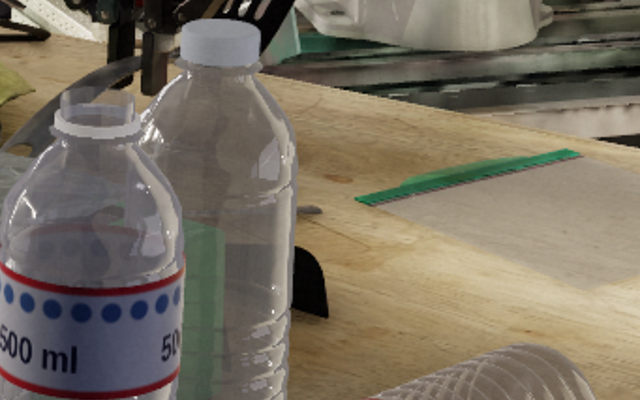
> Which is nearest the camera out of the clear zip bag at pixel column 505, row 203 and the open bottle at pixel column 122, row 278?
the open bottle
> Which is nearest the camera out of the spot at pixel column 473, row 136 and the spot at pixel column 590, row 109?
the spot at pixel column 473, row 136
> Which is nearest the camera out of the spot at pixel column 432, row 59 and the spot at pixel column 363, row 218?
the spot at pixel column 363, row 218
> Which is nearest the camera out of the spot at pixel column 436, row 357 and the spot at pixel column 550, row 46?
the spot at pixel column 436, row 357
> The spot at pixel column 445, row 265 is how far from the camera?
about 133 centimetres
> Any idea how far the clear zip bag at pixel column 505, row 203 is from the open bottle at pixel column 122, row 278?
about 57 centimetres
